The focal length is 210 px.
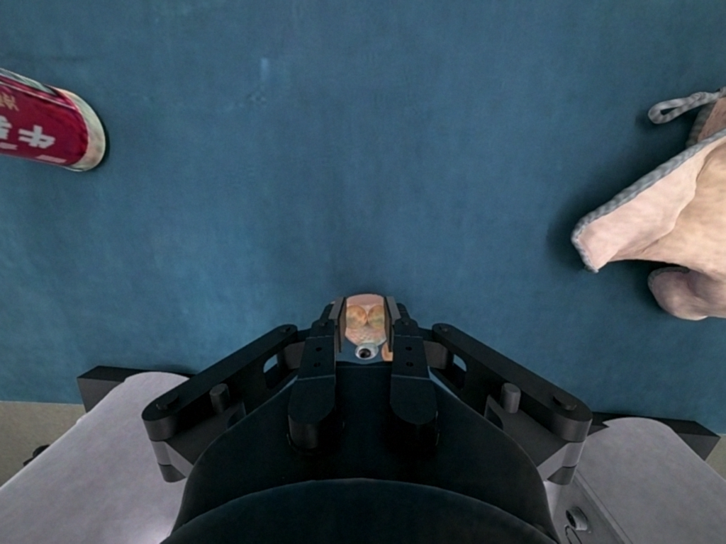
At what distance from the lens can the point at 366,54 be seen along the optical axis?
0.16 m

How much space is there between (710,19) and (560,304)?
226mm

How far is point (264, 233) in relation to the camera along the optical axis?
0.19m

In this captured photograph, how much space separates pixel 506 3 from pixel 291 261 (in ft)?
0.83

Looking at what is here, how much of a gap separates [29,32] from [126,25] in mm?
74

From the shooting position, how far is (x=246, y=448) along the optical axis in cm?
5.3

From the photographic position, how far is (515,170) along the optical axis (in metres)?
0.18

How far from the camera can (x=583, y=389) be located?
9.17 inches

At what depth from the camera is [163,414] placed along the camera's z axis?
0.202ft

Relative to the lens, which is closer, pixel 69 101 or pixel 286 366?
pixel 286 366

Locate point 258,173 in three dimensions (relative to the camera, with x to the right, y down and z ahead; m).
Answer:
(-0.089, -0.083, 0.180)

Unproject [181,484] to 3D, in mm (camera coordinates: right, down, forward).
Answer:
(-146, 170, 171)

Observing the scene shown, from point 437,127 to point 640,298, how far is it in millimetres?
254

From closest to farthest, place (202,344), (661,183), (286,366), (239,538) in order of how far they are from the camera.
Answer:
1. (239,538)
2. (286,366)
3. (661,183)
4. (202,344)

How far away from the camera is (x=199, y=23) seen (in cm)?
15.5

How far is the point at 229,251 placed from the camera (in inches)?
7.78

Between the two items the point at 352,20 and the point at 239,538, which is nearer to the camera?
the point at 239,538
